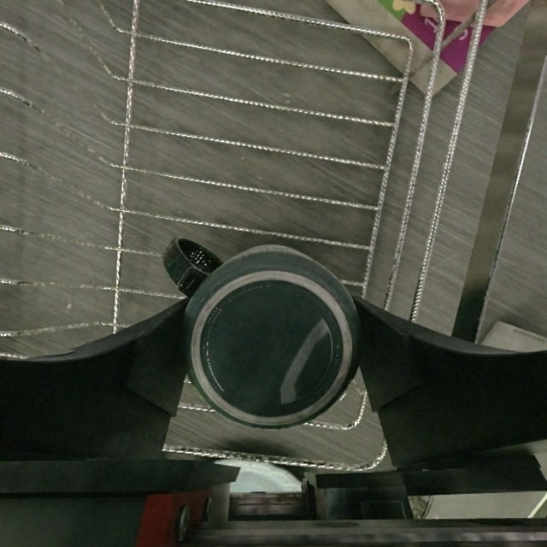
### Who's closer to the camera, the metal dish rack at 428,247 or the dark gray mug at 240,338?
dark gray mug

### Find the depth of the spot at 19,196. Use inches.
8.4

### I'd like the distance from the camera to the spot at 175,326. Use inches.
4.5

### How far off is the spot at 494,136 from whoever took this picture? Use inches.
8.2

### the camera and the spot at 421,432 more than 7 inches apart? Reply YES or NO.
NO

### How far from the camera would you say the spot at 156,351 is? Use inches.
3.8

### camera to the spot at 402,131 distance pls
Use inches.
8.2

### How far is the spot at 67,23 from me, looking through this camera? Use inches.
7.8

